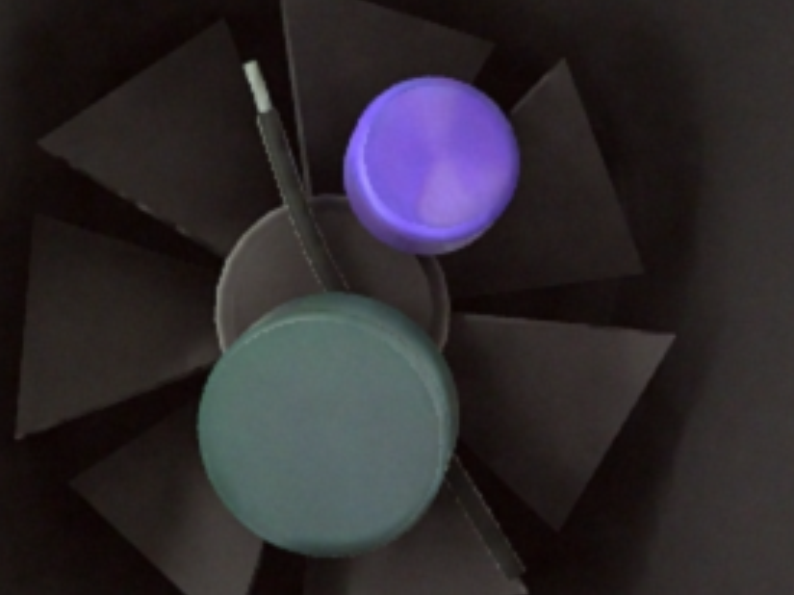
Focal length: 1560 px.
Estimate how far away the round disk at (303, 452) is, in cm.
23.6
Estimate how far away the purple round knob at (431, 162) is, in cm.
24.3
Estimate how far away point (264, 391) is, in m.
0.234
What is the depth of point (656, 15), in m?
0.262
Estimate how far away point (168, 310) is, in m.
0.265
